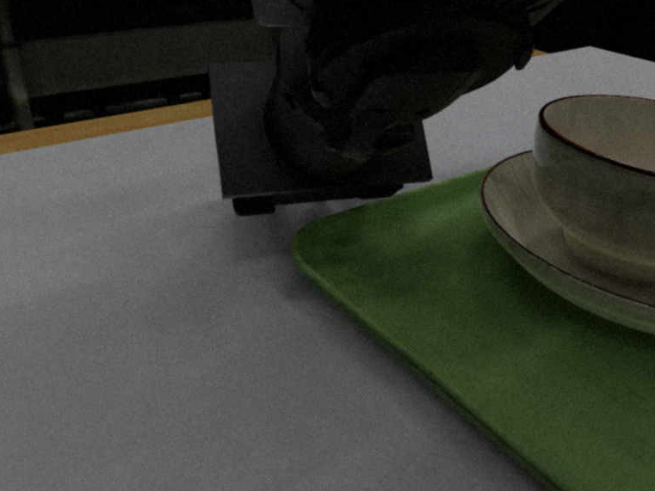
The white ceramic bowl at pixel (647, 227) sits 27.4 centimetres from the camera.
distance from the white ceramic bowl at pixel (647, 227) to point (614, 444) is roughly 9.2 centimetres
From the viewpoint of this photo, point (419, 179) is 31.8 centimetres away.
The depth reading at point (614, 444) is 23.9 centimetres.
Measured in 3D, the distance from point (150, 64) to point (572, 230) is 174.0 centimetres.
